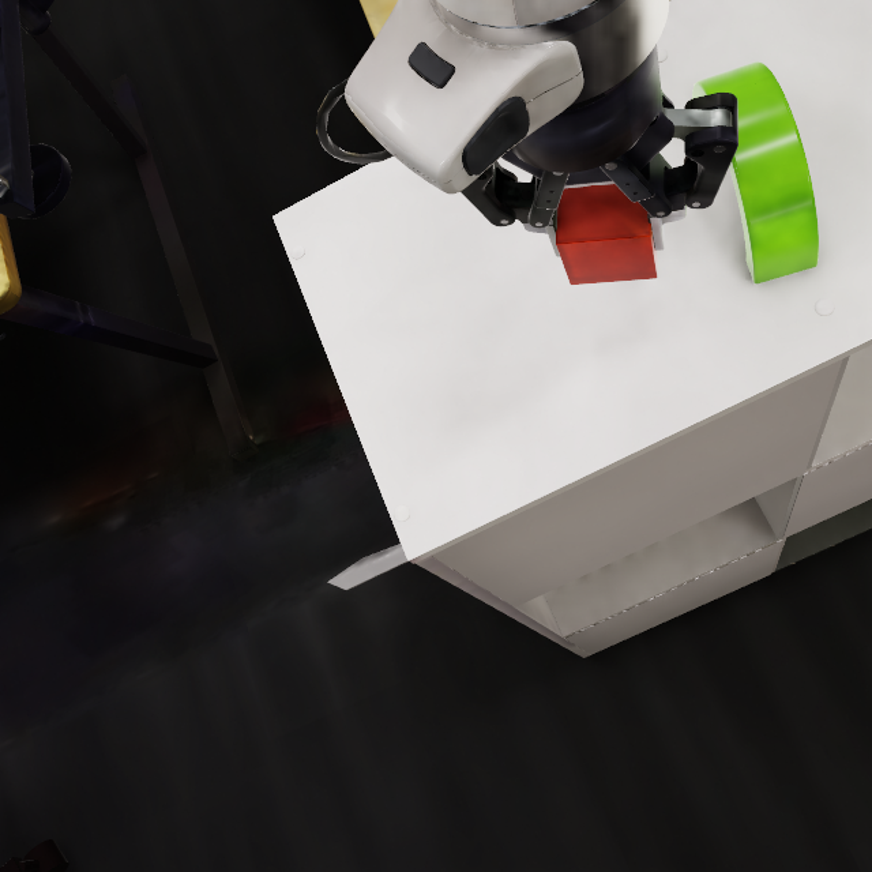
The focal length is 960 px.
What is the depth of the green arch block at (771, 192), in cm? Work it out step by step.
Actual span ≈ 13.4 cm
Edges: (731, 69), (797, 272)
Span in pixels = √((797 − 731)² + (272 − 69)²) = 213 px
Distance from the camera = focal length × actual span ÷ span in pixels = 960 × 13.4 ÷ 213 = 60.4 cm
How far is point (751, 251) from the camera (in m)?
0.60
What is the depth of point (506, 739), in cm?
146.7
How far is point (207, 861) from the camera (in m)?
1.54
